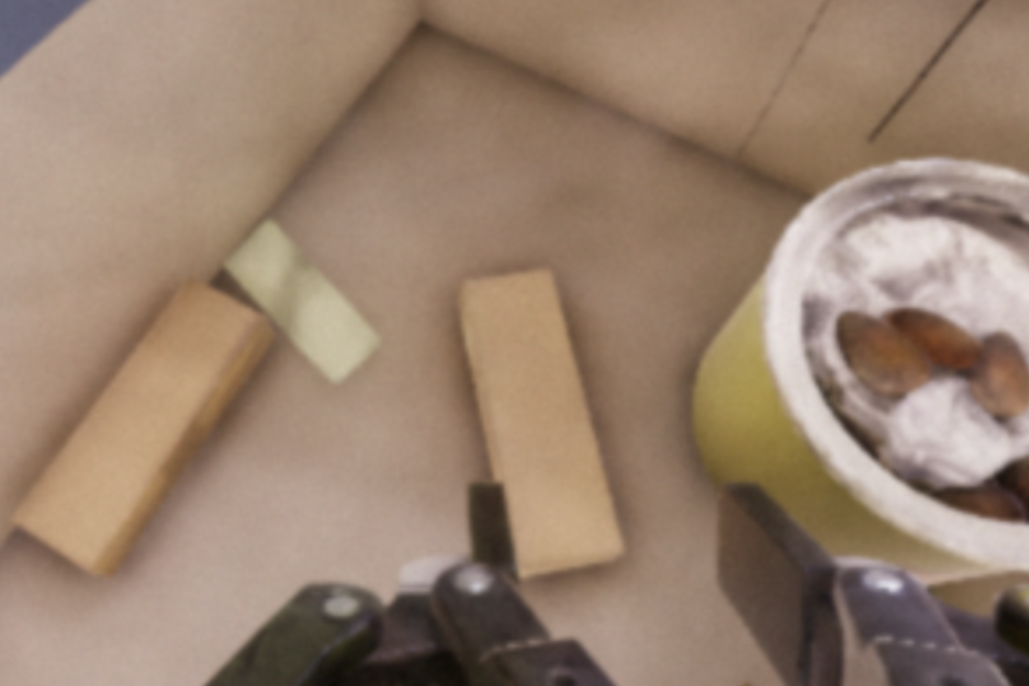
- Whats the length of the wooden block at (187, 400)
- 7.4cm
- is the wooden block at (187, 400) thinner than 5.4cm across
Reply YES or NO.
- YES
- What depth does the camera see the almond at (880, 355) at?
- 17.1cm
